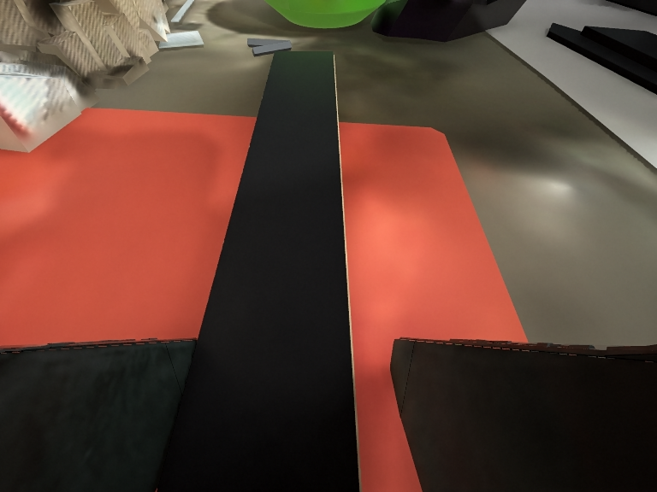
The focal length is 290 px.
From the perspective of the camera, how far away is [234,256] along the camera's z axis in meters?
0.090

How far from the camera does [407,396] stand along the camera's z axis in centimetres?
6.6

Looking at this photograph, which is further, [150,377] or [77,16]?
[77,16]

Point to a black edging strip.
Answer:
[590, 43]

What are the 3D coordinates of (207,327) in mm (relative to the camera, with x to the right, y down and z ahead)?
(-31, 21, 76)

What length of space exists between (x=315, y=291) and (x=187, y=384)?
3.8 centimetres

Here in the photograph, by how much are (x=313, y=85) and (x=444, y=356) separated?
0.522 feet

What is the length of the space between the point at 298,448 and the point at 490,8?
32.7 centimetres

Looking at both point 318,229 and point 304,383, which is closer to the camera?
point 304,383

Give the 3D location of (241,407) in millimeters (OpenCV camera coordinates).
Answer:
(-19, 36, 65)

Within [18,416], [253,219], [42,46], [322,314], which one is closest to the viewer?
[18,416]

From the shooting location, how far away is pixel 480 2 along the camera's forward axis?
0.227 metres

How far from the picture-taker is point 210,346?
0.239 ft

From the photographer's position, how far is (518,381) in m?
0.030

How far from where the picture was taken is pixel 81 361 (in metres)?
0.041

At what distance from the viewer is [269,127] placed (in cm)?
13.5

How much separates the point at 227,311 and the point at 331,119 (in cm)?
10.4

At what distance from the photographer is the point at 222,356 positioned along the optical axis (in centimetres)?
7.1
